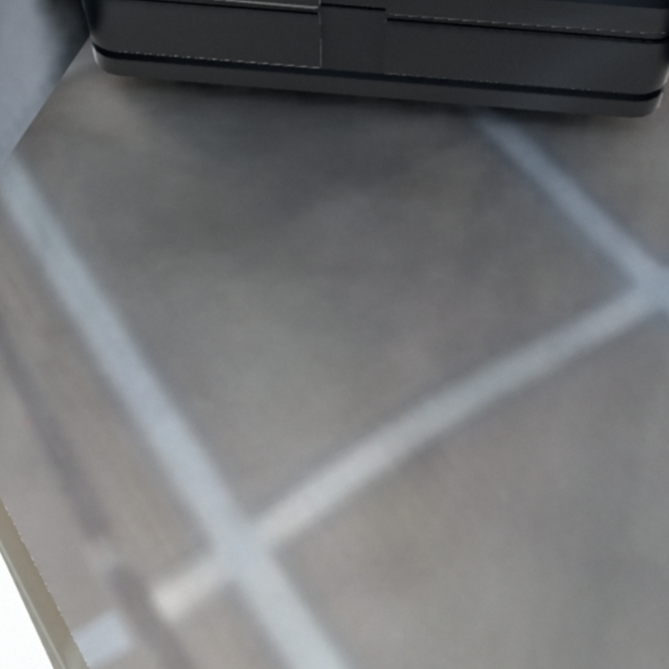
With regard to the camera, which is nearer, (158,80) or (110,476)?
(110,476)

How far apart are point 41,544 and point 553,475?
0.04 meters

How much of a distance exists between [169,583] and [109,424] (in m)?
0.01

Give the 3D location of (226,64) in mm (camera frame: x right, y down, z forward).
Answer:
(-10, -26, 114)

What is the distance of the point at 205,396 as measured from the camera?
0.10 metres

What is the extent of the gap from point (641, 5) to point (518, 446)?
0.04m

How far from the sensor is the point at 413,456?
9.6 cm

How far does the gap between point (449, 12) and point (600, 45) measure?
0.55 inches

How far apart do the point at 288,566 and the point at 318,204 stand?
35 mm

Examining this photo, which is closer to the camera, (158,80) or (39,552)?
(39,552)

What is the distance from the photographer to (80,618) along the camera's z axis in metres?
0.09

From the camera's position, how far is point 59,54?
0.342 feet

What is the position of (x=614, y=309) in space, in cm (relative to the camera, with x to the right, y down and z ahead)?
(2.4, -0.2, 10.4)

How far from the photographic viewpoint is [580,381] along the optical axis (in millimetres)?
100

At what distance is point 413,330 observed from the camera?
10.3cm

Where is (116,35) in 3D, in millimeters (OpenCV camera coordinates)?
(-21, -28, 112)

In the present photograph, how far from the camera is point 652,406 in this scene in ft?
0.32

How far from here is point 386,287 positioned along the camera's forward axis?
10.5 centimetres

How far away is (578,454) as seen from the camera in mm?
96
